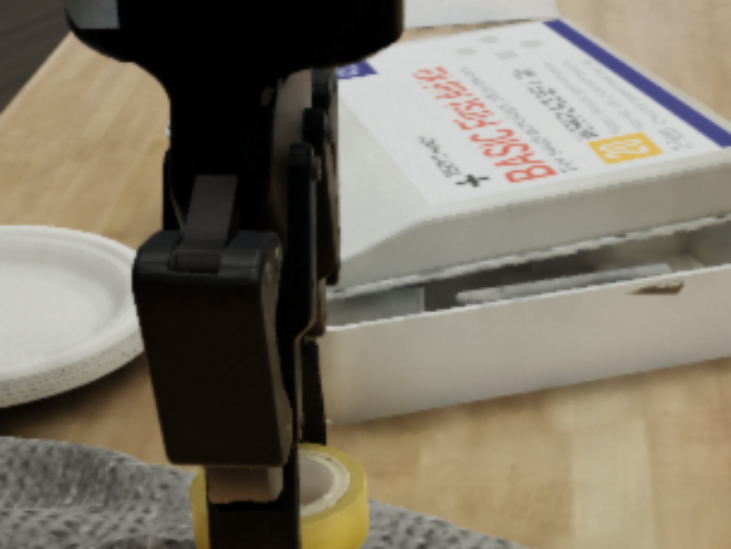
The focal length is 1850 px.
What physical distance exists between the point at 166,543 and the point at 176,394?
113 millimetres

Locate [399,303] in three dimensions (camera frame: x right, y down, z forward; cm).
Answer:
(1.2, 1.1, 68.3)

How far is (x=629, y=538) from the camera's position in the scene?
0.591 m

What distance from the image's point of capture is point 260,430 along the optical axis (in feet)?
1.301

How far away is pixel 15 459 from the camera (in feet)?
2.011

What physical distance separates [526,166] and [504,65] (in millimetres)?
132

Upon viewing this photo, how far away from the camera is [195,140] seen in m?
0.392

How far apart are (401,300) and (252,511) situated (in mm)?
253

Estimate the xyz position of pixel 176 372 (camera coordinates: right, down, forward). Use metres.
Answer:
(-0.040, 0.021, 0.387)

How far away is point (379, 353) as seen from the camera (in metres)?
0.659

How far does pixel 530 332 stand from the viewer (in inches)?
26.64

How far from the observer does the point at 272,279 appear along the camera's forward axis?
382 millimetres

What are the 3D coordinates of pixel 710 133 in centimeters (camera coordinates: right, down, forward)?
(13.3, -5.4, 71.7)

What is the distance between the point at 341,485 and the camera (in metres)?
0.466

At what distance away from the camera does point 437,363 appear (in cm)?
66.9
